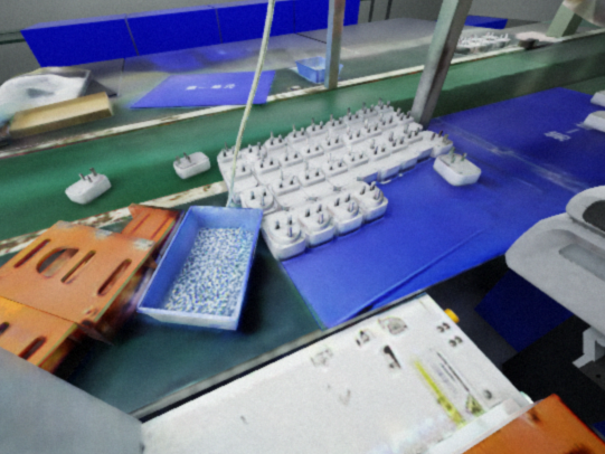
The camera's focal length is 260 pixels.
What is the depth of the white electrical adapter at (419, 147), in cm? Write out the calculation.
True size ≈ 8.7 cm
Opposite edges: (403, 129), (428, 158)
Apparent size = √((428 - 403)² + (158 - 129)²) = 38 px
Distance = focal length · true size / apparent size = 260 · 8.7 / 38 = 59.5 cm
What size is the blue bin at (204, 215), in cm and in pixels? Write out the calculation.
True size ≈ 19.3 cm
Opposite edges: (184, 324), (212, 205)
Apparent size = √((212 - 184)² + (324 - 205)²) = 122 px
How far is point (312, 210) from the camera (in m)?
0.446
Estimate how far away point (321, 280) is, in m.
0.397
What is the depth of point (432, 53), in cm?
60.1
